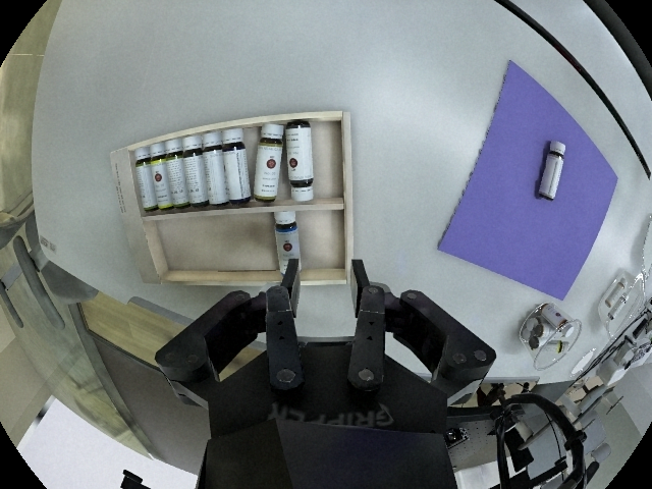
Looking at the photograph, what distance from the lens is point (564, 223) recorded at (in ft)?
0.88

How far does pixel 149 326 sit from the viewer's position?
1338 millimetres

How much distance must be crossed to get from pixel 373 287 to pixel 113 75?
39.8 cm

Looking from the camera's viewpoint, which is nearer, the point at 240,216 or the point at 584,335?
the point at 240,216

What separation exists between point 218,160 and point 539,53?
1.378 feet

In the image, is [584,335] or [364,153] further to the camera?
[584,335]

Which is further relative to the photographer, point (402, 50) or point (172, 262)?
point (172, 262)

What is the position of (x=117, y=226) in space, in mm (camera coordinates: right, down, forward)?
(-305, -26, 287)

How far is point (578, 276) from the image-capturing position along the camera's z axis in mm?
310

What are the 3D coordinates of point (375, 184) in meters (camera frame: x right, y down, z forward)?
(0.053, -0.063, 0.264)

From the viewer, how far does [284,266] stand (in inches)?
10.84

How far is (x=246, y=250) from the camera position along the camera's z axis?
0.971 feet

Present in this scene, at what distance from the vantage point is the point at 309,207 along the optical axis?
0.25 m

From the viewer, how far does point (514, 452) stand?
2.883 ft

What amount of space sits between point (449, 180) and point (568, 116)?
22.9cm

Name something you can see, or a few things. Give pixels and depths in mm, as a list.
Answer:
- purple mat (515, 160): 240 mm
- white bottle (174, 165): 231 mm

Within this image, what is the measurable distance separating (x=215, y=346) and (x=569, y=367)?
0.88 meters

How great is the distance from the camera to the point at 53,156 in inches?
9.30
